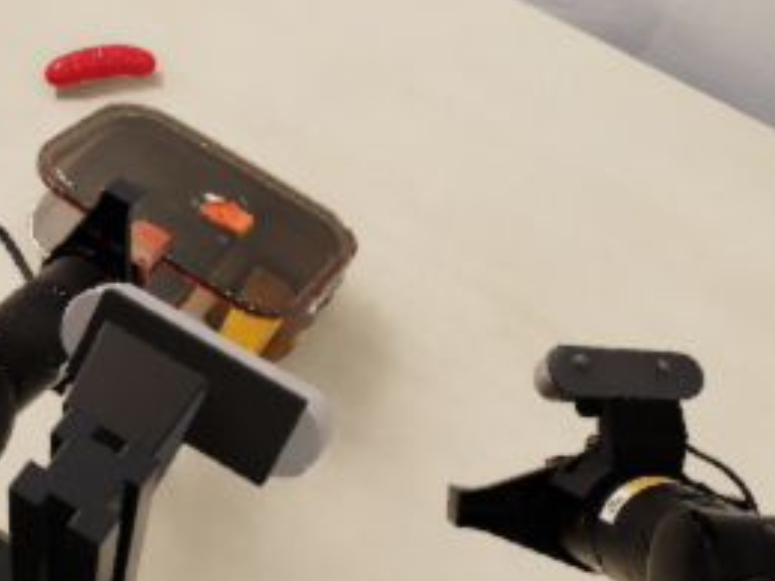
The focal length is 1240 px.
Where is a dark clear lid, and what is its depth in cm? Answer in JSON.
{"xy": [275, 278], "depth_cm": 85.4}
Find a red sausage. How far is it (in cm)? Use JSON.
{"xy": [117, 61], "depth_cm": 105.7}
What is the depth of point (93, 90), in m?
1.068
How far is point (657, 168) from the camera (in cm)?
111.1
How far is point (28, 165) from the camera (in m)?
1.014
